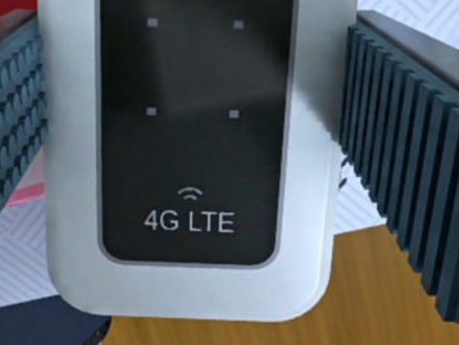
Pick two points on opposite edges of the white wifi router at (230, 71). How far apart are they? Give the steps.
True size ≈ 5.3 cm
Opposite edges: (44, 67), (343, 74)
Size in the image = √((343 − 44)² + (74 − 67)²) = 299 px
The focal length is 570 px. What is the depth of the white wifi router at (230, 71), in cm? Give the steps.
Distance = focal length × true size / size in the image = 570 × 5.3 / 299 = 10.1 cm
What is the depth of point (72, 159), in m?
0.106
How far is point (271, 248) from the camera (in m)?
0.110
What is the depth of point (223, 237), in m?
0.109
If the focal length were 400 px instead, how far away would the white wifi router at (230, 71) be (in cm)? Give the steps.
Distance = focal length × true size / size in the image = 400 × 5.3 / 299 = 7.1 cm
